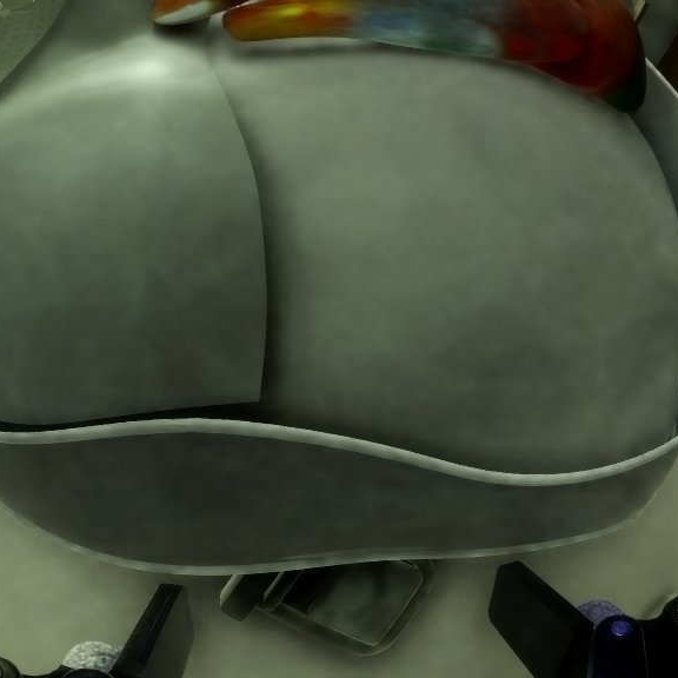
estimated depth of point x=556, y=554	10 cm.
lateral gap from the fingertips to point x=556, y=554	9 cm to the right.
